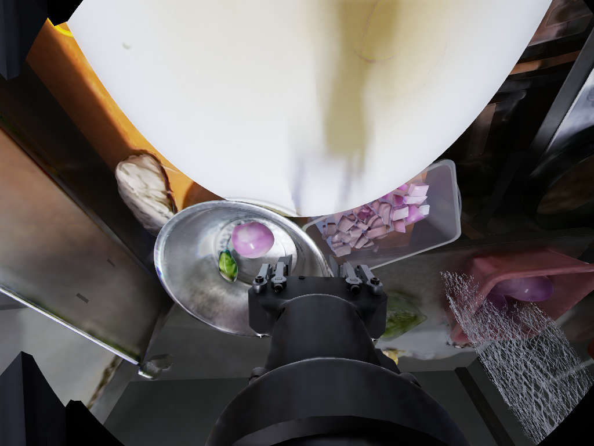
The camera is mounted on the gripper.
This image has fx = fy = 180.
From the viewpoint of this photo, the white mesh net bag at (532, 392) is 13.1 cm away.
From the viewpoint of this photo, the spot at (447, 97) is 18.4 cm away.
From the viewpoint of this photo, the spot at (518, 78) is 61.0 cm away.
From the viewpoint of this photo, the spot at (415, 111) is 19.1 cm away.
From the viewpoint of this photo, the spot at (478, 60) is 16.8 cm away.
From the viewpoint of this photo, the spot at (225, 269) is 37.9 cm away.
